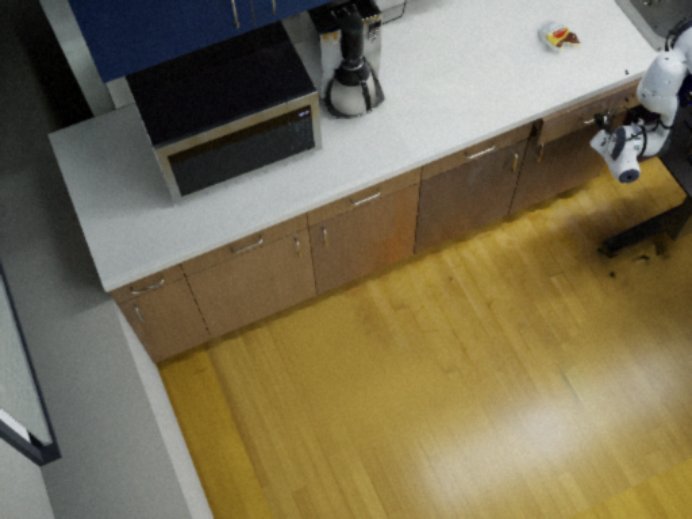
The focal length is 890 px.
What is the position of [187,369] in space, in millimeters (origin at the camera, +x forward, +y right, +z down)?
(3527, -626, 435)

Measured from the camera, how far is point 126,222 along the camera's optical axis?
2845 mm

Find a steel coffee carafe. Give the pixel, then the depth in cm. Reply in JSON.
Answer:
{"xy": [360, 93], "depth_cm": 291.5}

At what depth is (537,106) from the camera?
3.011m

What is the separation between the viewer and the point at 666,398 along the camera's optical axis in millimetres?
3428

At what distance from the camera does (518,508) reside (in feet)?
10.673

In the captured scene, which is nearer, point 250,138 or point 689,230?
point 250,138

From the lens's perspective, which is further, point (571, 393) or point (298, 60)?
point (571, 393)

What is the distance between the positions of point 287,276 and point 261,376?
46.7 cm

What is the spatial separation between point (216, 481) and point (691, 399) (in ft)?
5.998

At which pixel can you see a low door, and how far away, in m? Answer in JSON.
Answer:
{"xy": [268, 269], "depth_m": 3.179}

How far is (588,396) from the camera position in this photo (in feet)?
11.278

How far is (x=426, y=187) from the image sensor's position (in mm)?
3169

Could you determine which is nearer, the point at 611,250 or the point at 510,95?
the point at 510,95

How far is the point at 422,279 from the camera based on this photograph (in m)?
3.681

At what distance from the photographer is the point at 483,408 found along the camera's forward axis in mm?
3426

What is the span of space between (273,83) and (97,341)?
0.973m

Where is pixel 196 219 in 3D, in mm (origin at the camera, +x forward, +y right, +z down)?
(2843, -475, -127)

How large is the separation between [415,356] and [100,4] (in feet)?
6.248
